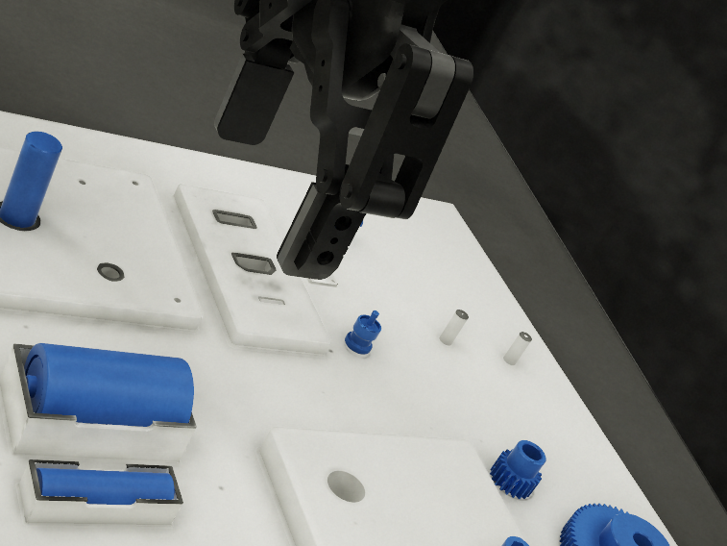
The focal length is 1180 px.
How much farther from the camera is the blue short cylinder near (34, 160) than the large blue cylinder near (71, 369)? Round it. about 8 centimetres
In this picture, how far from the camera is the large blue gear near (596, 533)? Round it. about 54 centimetres
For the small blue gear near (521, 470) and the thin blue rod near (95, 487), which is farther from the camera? the small blue gear
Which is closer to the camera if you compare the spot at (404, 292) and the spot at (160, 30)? the spot at (404, 292)
